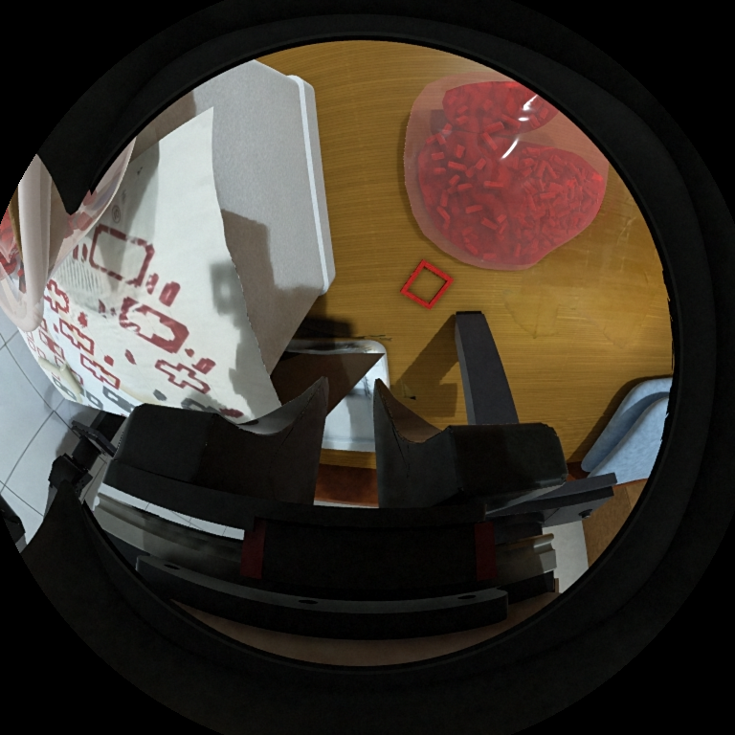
Input: closest to cam between the surface at (354, 371) and the surface at (266, 653)?
Output: The surface at (266, 653)
Input: which of the surface at (152, 336) and the surface at (335, 587) does the camera see from farther away
Output: The surface at (152, 336)
Input: The surface at (186, 325) closer than the surface at (296, 383)? Yes or no?
Output: Yes
Input: From this vantage point, how far off is the surface at (125, 345)?
Output: 6 inches
Input: Report the point-to-point distance between the surface at (296, 383) and the surface at (152, 336).
Output: 9 inches
Input: I want to know how far the surface at (354, 371) is from the surface at (266, 653).
Output: 15 inches
